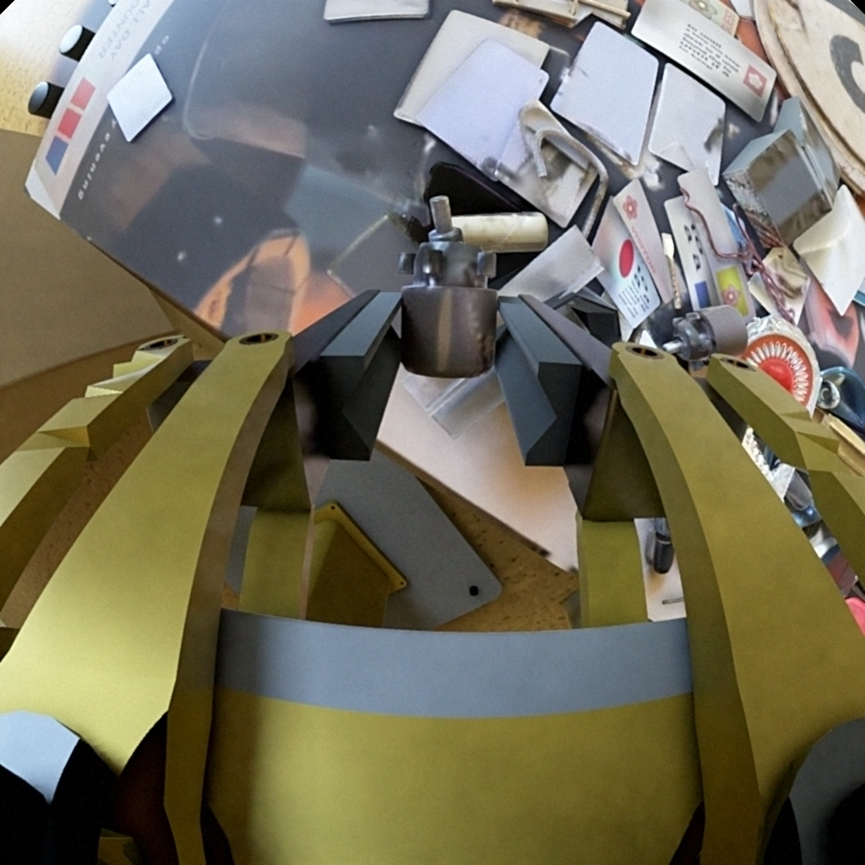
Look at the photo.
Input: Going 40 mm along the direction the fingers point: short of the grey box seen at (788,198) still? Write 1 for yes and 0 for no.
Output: 1
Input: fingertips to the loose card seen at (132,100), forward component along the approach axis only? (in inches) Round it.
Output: 4 in
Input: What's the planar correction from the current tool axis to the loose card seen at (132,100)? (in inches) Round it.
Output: 8 in to the left; 6 in up
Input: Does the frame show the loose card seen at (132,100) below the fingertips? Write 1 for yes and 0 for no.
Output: 0
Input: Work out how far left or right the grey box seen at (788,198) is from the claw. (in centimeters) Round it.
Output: 18 cm to the right
